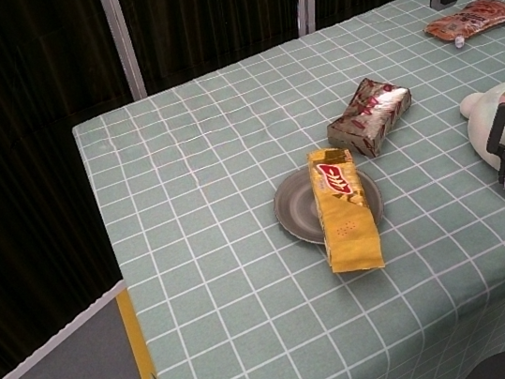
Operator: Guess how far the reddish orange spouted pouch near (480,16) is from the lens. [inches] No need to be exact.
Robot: approx. 36 inches
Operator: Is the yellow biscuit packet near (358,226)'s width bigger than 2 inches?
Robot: yes
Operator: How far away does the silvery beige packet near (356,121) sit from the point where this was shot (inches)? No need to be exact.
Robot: approx. 27 inches
